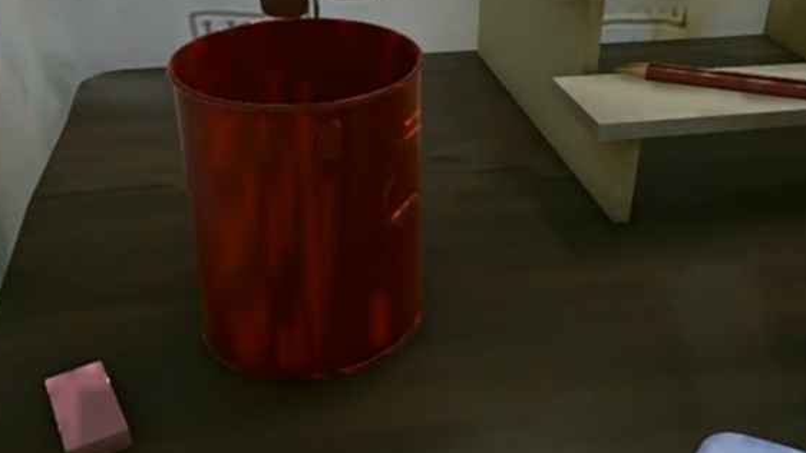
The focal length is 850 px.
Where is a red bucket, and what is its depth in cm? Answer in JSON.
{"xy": [329, 118], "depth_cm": 29.9}
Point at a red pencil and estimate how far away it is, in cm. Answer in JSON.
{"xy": [742, 85], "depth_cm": 46.7}
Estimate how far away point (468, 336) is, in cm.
38.1
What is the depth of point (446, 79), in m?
0.636
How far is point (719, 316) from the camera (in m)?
0.402
